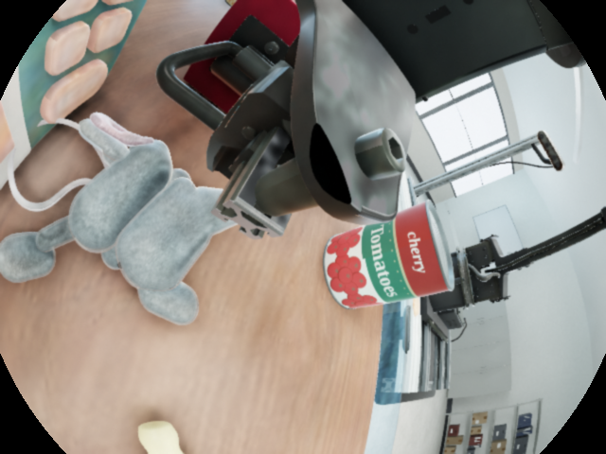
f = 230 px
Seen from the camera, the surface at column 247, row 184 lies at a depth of 3 centimetres.
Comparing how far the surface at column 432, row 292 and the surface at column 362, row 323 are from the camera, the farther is the surface at column 362, row 323.
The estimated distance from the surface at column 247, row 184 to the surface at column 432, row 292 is 14 centimetres.
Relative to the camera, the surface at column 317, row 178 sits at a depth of 2 centimetres.
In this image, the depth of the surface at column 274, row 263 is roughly 13 centimetres.
